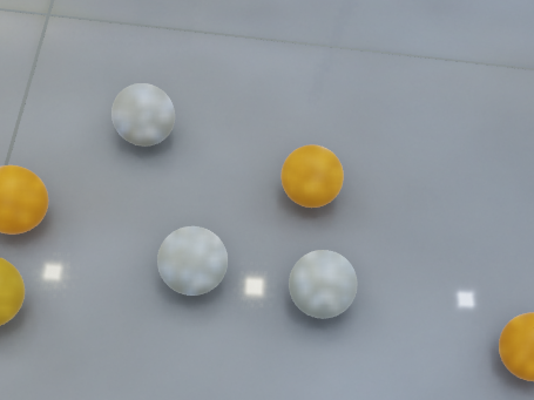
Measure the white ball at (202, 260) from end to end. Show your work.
True size ≈ 4.0 cm
Edge pixels: (157, 260), (227, 260)
Apparent size = 227 - 157 = 70 px
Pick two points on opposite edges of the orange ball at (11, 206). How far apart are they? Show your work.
True size ≈ 4.0 cm
Edge pixels: (11, 165), (11, 234)
Apparent size = 234 - 165 = 69 px
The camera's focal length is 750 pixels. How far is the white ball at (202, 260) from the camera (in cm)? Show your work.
Distance from the camera = focal length · true size / apparent size = 750 · 4.0 / 70 = 42.9 cm
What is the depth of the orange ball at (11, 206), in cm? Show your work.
Distance from the camera = focal length · true size / apparent size = 750 · 4.0 / 69 = 43.5 cm
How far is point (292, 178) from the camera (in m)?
0.47
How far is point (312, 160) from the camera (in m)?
0.47
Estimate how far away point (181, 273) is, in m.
0.42
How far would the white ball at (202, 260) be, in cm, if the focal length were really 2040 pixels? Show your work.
Distance from the camera = focal length · true size / apparent size = 2040 · 4.0 / 70 = 116.6 cm
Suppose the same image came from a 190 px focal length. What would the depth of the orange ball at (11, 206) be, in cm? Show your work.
Distance from the camera = focal length · true size / apparent size = 190 · 4.0 / 69 = 11.0 cm
